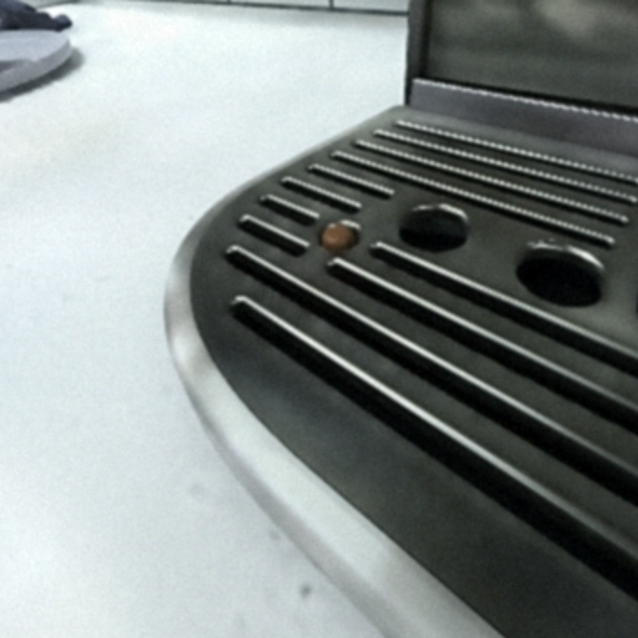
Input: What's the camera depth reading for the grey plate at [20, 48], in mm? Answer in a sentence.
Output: From the lens, the grey plate at [20, 48] is about 446 millimetres away.
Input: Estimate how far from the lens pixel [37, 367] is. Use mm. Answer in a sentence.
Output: Measured from the camera, pixel [37, 367] is 146 millimetres away.
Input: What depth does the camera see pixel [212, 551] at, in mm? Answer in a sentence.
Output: Pixel [212, 551] appears at a camera distance of 106 millimetres.
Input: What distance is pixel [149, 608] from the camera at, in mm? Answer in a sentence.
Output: The photo places pixel [149, 608] at a depth of 102 millimetres.
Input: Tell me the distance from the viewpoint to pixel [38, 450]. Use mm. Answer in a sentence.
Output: Pixel [38, 450] sits 127 millimetres from the camera.
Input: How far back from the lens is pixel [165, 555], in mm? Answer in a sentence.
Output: The photo places pixel [165, 555] at a depth of 107 millimetres.
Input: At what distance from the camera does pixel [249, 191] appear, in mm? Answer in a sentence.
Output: Pixel [249, 191] sits 118 millimetres from the camera.
